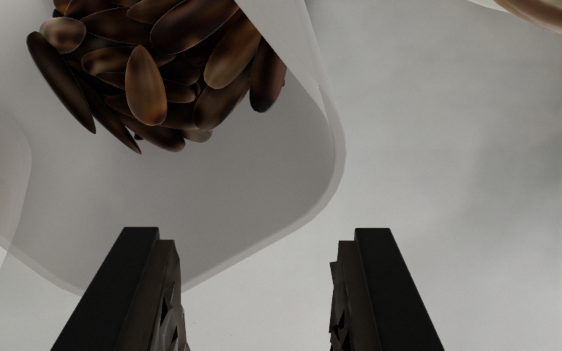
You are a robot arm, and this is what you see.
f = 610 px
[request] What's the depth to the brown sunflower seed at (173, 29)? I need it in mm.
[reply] about 123 millimetres
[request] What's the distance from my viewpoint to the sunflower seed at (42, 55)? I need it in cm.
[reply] about 13.3 centimetres
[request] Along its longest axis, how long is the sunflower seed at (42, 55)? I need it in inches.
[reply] about 1.0 inches
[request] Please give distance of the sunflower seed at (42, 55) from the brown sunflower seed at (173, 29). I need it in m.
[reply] about 0.033 metres
